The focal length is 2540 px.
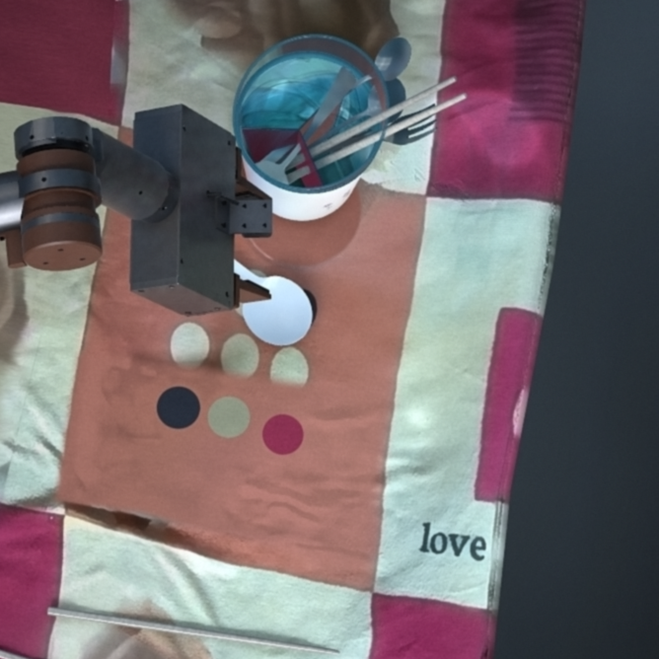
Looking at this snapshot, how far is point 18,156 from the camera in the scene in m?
1.812

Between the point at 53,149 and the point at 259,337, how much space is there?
17.22 inches

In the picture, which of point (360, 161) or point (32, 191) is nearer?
point (32, 191)

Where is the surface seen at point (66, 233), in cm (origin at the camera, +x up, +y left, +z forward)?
(6.7, 18.3, 176.5)

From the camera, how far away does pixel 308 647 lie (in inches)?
83.17

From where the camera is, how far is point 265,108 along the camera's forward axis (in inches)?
86.40

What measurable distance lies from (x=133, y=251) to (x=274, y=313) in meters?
0.280

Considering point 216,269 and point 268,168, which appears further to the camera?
point 268,168

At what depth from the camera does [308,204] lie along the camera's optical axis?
215.3cm

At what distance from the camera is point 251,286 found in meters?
2.023

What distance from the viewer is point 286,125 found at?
2.233 meters

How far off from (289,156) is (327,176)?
0.065 meters

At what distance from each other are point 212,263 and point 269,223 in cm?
5.9

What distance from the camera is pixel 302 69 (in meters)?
2.159

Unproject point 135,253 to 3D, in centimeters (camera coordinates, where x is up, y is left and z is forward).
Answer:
(5.8, 14.7, 193.1)

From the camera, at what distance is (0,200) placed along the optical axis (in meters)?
1.787

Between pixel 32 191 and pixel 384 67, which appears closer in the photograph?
pixel 32 191
